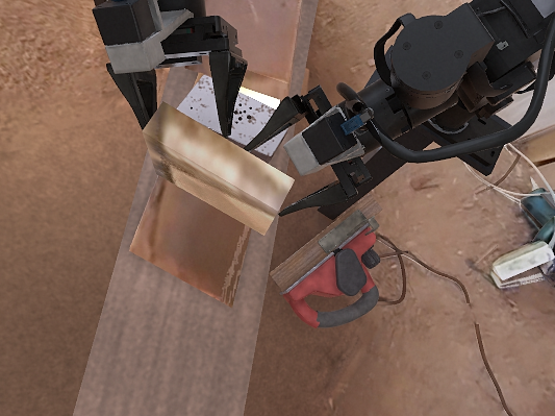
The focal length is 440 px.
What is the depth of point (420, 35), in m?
0.33
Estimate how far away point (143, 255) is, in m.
0.50
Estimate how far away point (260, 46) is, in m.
0.58
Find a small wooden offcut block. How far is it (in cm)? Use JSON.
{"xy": [263, 186], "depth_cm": 39.7}
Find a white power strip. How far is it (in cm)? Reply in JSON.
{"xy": [535, 252], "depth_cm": 119.8}
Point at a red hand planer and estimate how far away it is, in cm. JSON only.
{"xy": [339, 267], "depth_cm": 102.8}
